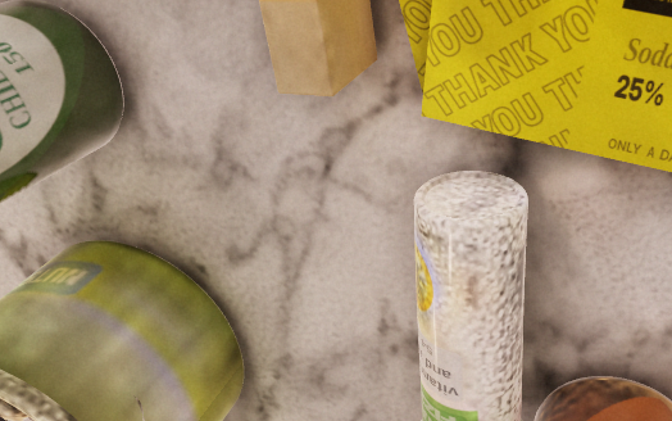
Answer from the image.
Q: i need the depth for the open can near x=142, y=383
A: 21.5 cm.
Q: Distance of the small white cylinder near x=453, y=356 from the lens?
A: 16.7 cm.
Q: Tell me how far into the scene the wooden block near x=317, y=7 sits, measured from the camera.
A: 13.8 cm.
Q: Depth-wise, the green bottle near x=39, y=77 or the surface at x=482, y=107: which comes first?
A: The surface at x=482, y=107.
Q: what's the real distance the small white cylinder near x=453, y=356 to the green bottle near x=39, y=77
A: 12.9 cm.
